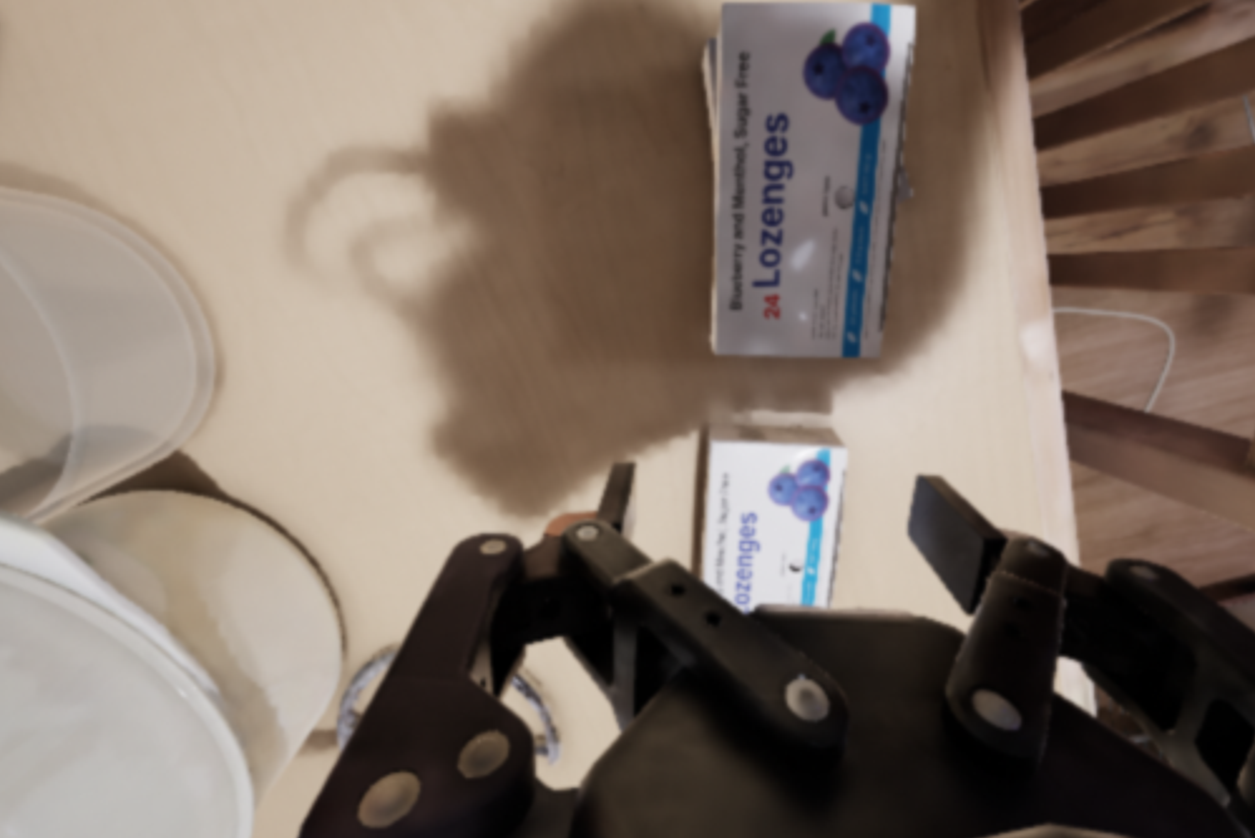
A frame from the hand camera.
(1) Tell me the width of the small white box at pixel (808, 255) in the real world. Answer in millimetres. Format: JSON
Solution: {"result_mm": 68}
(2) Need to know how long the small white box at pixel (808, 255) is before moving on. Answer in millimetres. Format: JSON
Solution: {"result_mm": 120}
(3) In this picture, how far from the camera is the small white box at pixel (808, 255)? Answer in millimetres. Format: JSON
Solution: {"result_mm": 183}
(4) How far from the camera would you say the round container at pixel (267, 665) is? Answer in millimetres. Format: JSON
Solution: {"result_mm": 237}
